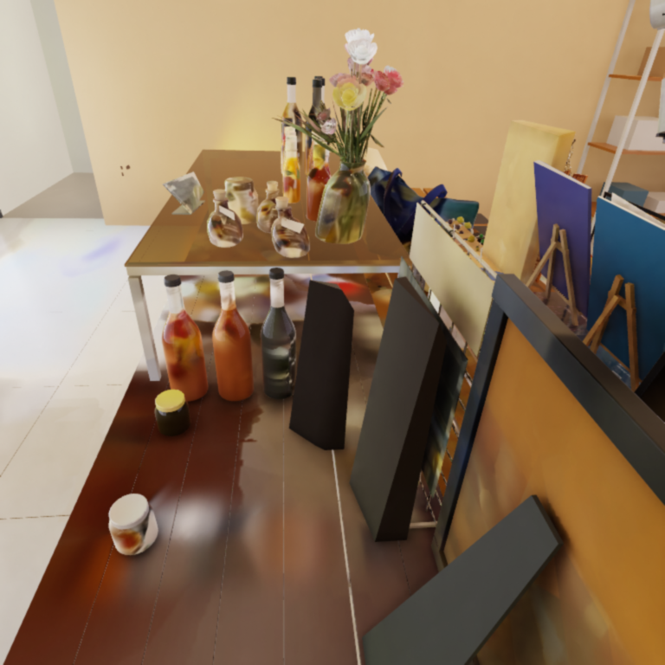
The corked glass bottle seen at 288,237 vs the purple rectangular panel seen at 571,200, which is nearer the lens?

purple rectangular panel

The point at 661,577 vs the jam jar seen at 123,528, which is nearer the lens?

point at 661,577

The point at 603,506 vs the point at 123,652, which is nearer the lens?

point at 603,506

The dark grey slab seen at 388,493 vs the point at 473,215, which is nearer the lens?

dark grey slab seen at 388,493

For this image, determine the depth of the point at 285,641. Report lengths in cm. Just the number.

63.1

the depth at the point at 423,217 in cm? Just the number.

74.3

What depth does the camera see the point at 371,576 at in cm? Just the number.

71.3

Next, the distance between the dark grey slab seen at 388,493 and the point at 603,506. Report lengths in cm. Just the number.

38.8

